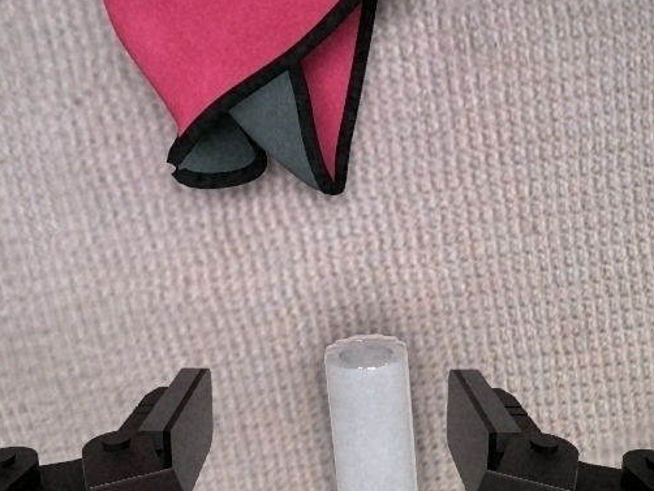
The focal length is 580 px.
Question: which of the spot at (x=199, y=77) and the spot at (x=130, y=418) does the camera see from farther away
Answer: It's the spot at (x=199, y=77).

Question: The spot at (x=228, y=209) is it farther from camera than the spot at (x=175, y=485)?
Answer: yes

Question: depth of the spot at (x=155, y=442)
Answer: It's 11.4 cm away.

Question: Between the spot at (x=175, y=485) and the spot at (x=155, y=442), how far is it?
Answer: Somewhere around 3.2 cm.

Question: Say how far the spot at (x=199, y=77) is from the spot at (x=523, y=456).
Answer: About 22.8 cm, straight-line.

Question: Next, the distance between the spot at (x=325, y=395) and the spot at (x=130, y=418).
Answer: It's about 22.8 cm.

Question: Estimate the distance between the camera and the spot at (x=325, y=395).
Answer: 34.6 cm from the camera.

